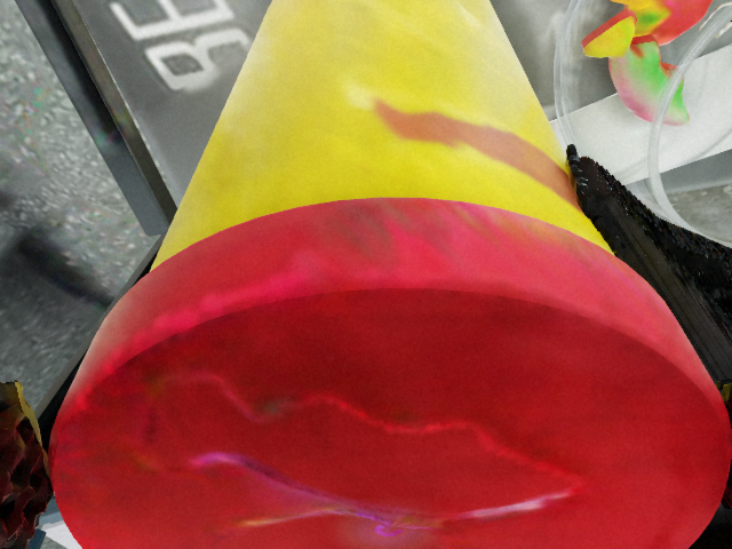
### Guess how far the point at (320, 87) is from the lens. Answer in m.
0.096 metres

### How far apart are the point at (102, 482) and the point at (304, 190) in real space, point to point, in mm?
43 millimetres

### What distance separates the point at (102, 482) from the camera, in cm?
7.2 centimetres

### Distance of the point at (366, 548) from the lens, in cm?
8.3 centimetres

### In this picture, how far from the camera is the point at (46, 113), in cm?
60.5 centimetres

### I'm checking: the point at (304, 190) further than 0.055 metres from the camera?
yes

